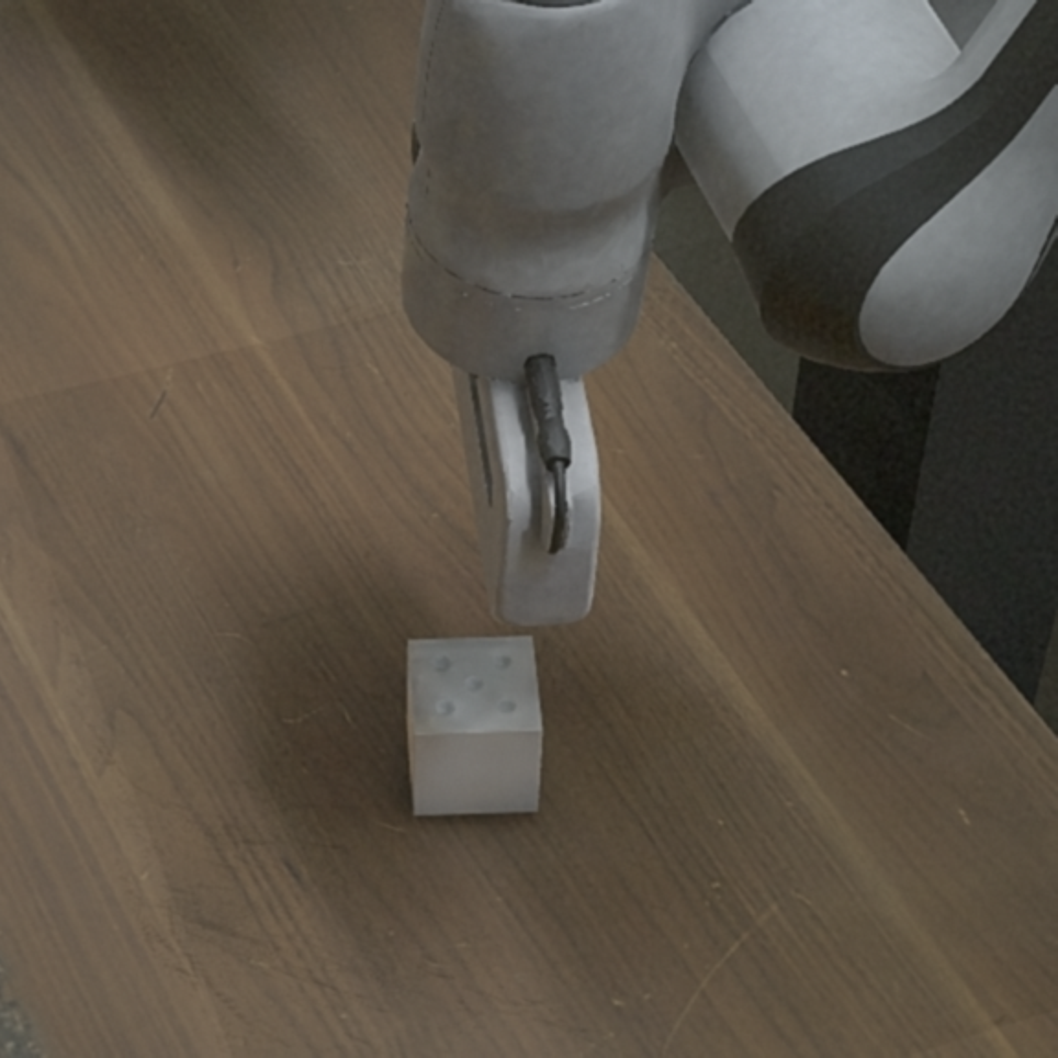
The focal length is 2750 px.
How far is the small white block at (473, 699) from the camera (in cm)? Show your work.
Physical span ~ 7.4 cm
Edges: (471, 637), (477, 813)
Span in the image = sqrt((477 - 471)**2 + (813 - 637)**2) = 176 px
Distance = focal length * physical span / span in the image = 2750 * 7.4 / 176 = 115.6 cm
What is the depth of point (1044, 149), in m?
0.85
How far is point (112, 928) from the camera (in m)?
1.13
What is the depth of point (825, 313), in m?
0.87
